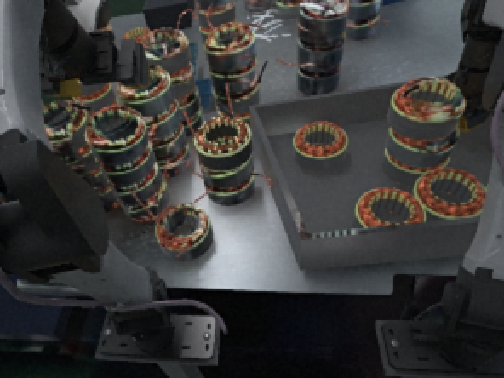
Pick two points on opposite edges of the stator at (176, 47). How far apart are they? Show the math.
Physical span ≈ 10.1 cm
Opposite edges: (165, 29), (188, 66)
Span in pixels = √((188 − 165)² + (66 − 29)²) = 44 px
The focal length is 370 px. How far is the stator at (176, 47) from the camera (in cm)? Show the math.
Distance = focal length × physical span / span in pixels = 370 × 10.1 / 44 = 84.9 cm
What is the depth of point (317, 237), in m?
0.600
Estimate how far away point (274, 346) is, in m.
1.287
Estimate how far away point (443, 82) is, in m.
0.632
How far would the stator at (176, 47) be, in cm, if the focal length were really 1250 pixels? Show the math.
Distance = focal length × physical span / span in pixels = 1250 × 10.1 / 44 = 286.9 cm
